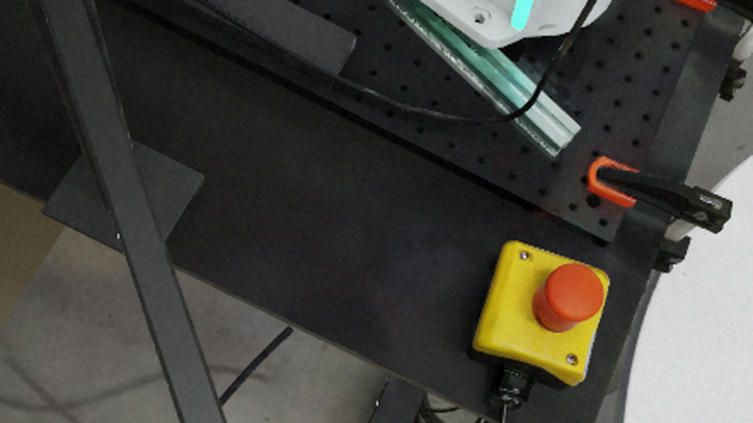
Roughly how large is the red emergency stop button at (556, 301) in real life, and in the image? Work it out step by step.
Physical size ≈ 4.9 cm
Edges: (533, 315), (599, 278)
Size in the image = √((599 - 533)² + (315 - 278)²) = 76 px
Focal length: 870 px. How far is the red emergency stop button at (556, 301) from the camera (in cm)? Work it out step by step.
Distance from the camera = focal length · physical size / size in the image = 870 · 4.9 / 76 = 56.1 cm
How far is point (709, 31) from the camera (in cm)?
74.0
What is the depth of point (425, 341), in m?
0.606
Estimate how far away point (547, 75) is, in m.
0.539
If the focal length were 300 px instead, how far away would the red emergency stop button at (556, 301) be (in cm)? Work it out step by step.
Distance from the camera = focal length · physical size / size in the image = 300 · 4.9 / 76 = 19.3 cm
